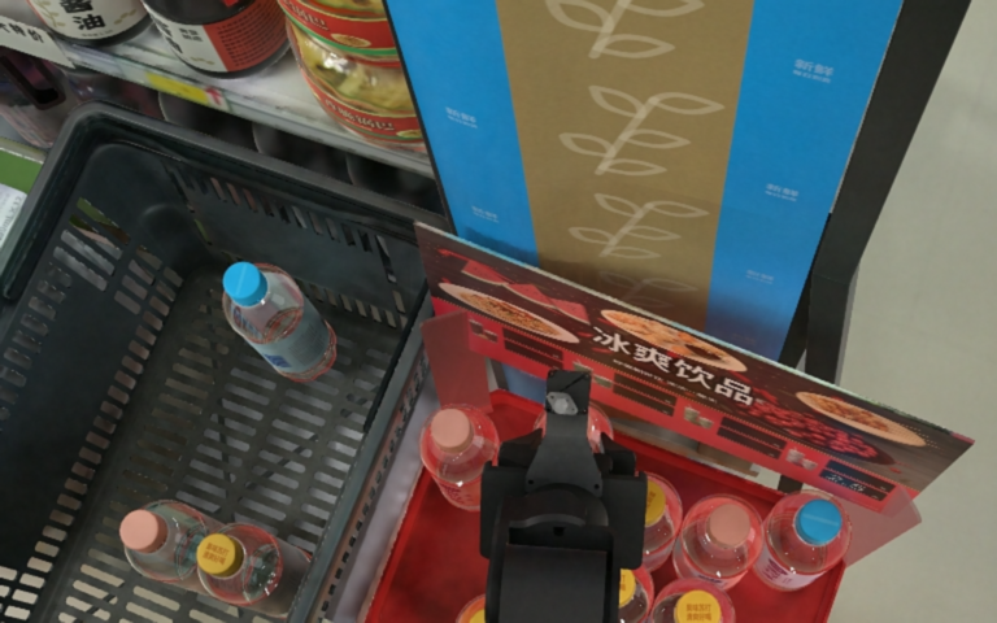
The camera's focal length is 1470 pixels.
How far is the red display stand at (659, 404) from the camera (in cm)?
94.8
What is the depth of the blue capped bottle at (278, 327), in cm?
116.4
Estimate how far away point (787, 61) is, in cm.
59.0
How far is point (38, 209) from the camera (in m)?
1.094
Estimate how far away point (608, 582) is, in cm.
82.3
